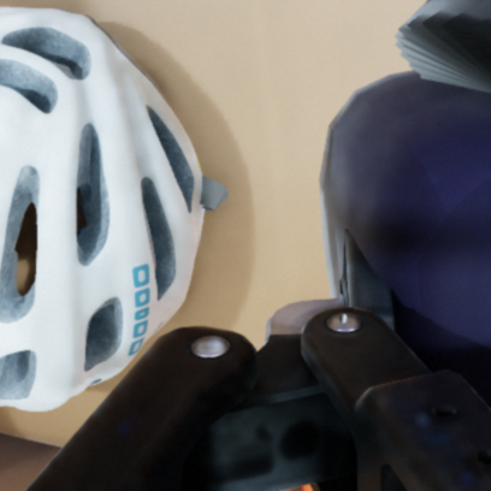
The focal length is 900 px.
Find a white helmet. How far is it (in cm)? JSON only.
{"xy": [140, 187], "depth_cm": 45.4}
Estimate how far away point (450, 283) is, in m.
0.129
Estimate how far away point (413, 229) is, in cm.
13.4
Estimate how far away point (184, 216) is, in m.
0.484
